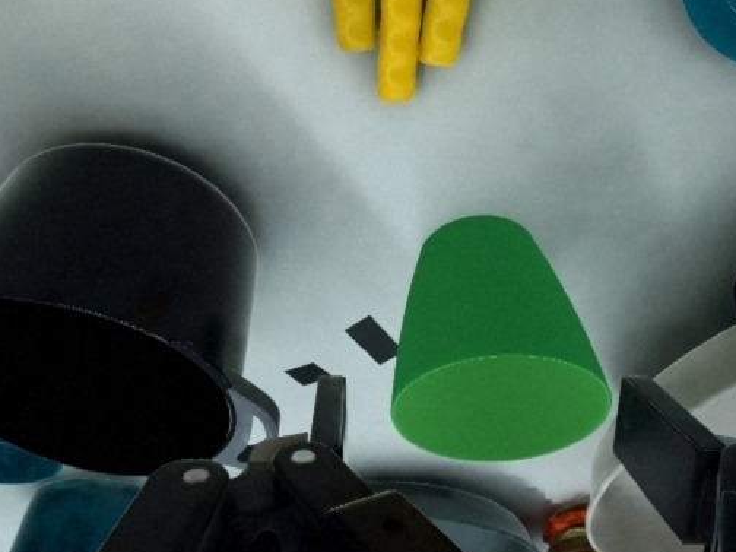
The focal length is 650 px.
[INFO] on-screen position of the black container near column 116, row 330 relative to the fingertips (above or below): Above.
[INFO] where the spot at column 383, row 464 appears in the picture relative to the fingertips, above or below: Below.
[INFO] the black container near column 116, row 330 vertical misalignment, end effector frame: Down 28 mm.
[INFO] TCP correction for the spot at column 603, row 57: Right 50 mm, up 89 mm.
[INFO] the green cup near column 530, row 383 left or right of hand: Right.
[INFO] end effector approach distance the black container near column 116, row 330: 133 mm.
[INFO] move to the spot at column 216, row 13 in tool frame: Left 75 mm, up 102 mm, forward 65 mm.
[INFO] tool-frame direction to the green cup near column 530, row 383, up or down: Down.
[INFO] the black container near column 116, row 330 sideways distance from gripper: Left 143 mm.
